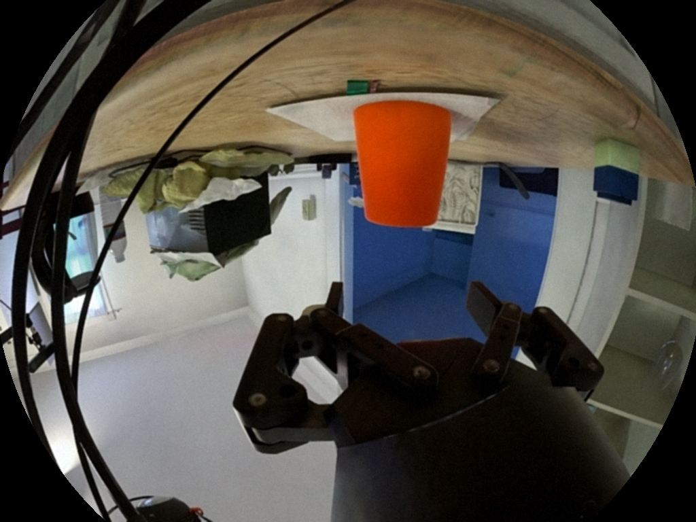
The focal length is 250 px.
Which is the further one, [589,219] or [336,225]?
[336,225]

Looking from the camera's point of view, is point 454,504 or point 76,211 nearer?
point 454,504

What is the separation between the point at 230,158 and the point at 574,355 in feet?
1.228

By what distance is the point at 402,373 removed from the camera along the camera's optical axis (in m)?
0.068

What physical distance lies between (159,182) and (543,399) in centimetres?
42.9

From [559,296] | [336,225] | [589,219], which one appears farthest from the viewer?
[336,225]

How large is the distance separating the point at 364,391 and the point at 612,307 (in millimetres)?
519

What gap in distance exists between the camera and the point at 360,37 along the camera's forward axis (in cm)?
6.5

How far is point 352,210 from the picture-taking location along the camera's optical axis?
1266mm

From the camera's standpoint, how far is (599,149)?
10.3 centimetres

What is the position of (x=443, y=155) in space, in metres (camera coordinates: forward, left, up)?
(0.148, -0.065, 0.072)

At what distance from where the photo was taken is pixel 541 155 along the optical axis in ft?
0.760

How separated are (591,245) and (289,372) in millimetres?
804

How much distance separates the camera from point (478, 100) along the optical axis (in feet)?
0.336

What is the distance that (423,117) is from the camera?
0.130 metres

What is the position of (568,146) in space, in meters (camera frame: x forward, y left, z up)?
(0.150, -0.213, 0.111)

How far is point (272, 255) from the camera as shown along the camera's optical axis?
203.6 centimetres
